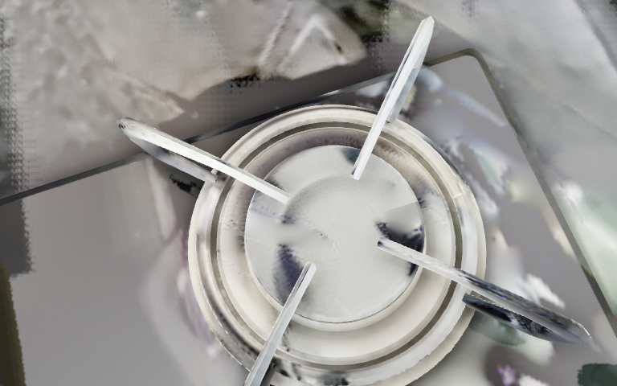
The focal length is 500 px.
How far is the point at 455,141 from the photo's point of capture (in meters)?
0.236

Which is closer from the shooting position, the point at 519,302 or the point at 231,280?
the point at 519,302

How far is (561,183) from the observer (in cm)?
23.6

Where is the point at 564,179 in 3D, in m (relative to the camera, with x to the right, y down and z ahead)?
(0.120, -0.006, 0.237)

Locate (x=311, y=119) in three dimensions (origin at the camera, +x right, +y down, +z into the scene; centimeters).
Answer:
(0.1, -3.4, 23.2)

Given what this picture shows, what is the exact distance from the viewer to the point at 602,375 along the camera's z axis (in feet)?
0.665

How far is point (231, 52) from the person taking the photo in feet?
0.880

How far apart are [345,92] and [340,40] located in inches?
1.44

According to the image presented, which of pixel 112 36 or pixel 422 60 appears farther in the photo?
pixel 112 36

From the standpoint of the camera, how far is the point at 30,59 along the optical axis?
0.901 ft

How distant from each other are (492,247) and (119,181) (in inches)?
6.86

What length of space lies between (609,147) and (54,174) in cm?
27.1

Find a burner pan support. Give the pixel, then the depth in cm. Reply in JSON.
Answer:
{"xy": [546, 318], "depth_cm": 16.7}

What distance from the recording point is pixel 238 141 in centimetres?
24.0

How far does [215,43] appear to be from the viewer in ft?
0.888

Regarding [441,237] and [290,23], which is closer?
[441,237]

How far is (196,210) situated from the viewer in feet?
0.756

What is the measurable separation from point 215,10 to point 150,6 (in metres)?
0.037
